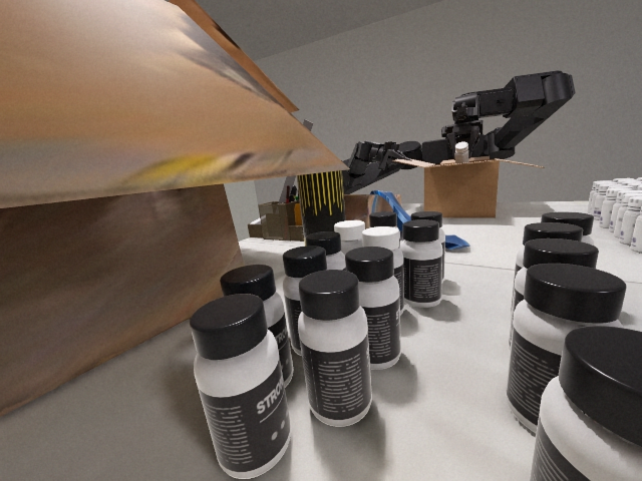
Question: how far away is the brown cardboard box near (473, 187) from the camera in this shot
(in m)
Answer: 0.714 m

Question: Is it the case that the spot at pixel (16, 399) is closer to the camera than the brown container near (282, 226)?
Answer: yep

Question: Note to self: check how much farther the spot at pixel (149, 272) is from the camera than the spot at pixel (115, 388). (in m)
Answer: 0.064 m

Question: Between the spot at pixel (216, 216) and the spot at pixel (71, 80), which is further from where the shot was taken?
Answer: the spot at pixel (216, 216)

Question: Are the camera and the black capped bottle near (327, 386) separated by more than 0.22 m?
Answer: nope

